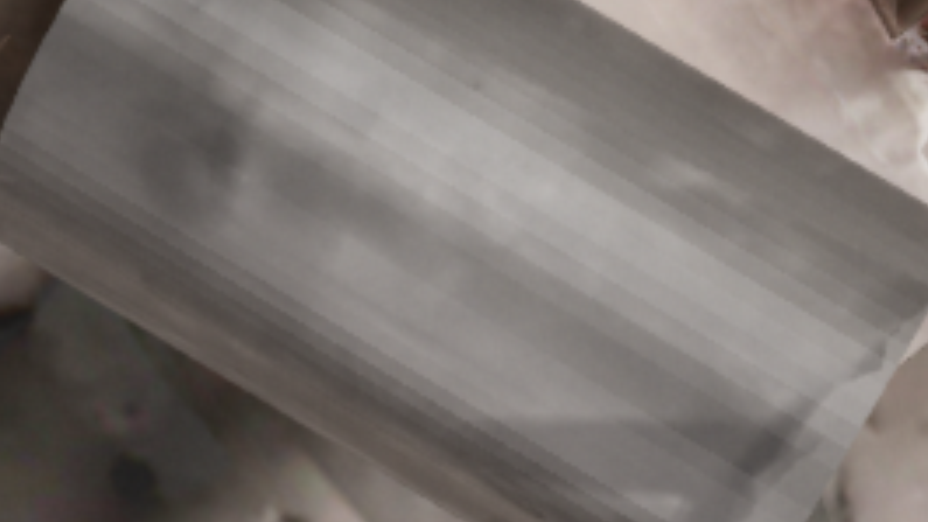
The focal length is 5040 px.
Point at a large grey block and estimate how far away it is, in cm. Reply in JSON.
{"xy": [330, 134], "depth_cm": 171.0}
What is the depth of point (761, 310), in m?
1.698
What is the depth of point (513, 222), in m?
1.703
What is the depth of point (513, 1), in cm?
174.7
